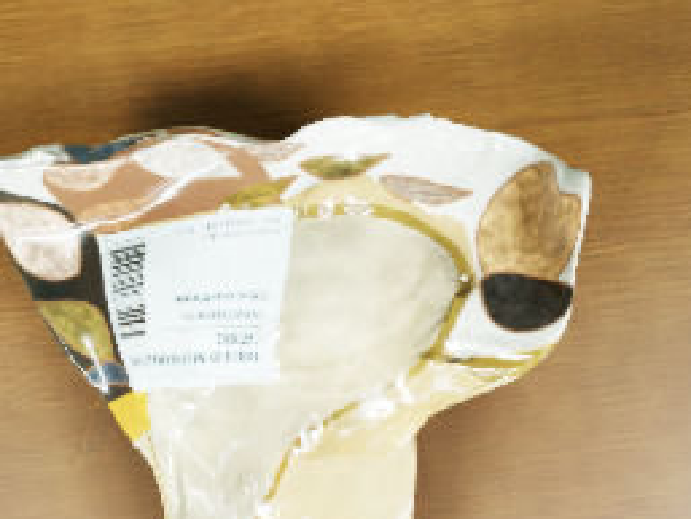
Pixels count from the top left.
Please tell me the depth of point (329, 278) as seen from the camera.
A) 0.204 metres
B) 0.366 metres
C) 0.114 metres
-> A)
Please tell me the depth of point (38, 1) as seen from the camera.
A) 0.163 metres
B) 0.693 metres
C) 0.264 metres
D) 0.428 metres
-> C)
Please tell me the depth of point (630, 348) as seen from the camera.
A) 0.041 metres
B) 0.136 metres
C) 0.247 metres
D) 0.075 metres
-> C)
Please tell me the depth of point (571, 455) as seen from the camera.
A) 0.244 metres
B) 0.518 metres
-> A)
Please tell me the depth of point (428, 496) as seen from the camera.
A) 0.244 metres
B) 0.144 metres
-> A)
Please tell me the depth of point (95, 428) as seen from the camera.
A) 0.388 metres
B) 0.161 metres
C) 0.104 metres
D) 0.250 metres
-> D)
